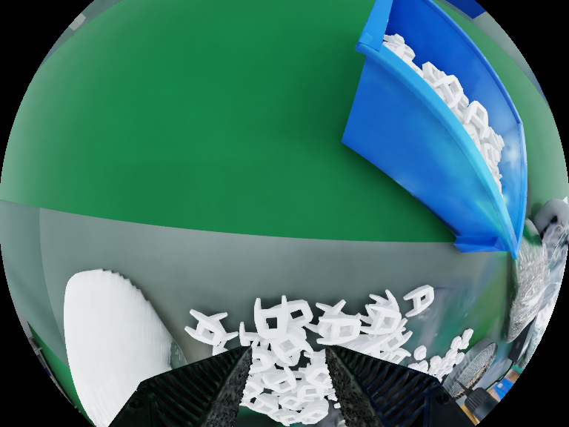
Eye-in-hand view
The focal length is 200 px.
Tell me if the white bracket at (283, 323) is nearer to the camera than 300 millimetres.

Yes

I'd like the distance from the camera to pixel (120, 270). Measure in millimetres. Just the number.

135

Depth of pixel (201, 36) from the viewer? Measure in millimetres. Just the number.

136

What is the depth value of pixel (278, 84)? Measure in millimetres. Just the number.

136

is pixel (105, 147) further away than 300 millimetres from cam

No

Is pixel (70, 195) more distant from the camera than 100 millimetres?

Yes

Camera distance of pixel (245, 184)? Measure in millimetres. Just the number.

135

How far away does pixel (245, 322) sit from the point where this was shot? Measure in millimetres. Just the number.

135

